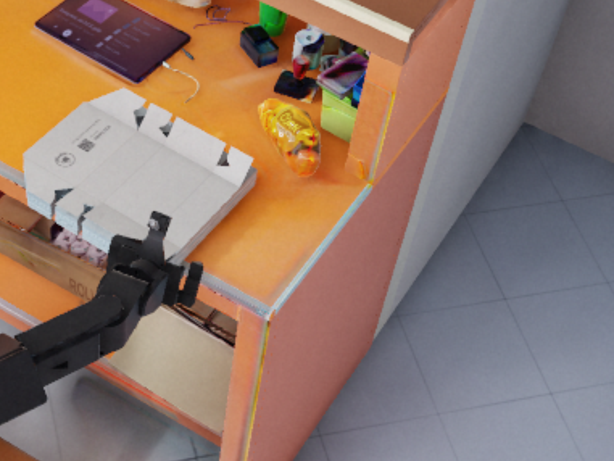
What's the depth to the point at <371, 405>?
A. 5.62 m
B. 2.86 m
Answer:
B
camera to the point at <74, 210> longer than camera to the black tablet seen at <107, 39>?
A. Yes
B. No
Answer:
B
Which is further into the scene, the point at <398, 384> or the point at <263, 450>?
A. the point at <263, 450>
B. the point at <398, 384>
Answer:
B
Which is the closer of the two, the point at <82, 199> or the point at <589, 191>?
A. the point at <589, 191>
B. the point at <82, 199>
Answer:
B
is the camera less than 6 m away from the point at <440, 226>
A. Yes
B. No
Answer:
A
